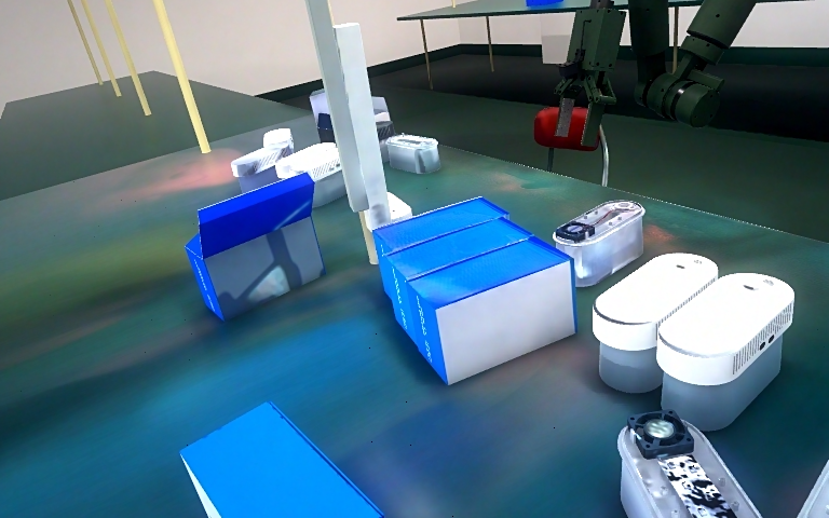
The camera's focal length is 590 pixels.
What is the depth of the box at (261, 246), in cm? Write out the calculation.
Actual size ≈ 18.9 cm
Edges: (194, 271), (313, 228)
Apparent size = √((313 - 194)² + (271 - 228)²) = 127 px
Depth = focal length × actual size / apparent size = 590 × 18.9 / 127 = 87.8 cm
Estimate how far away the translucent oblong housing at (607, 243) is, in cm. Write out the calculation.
Actual size ≈ 9.6 cm
Edges: (590, 209), (620, 268)
Apparent size = √((620 - 590)² + (268 - 209)²) = 66 px
Depth = focal length × actual size / apparent size = 590 × 9.6 / 66 = 85.8 cm
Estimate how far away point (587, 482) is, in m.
0.514
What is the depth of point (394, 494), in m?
0.536
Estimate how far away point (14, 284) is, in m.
1.153
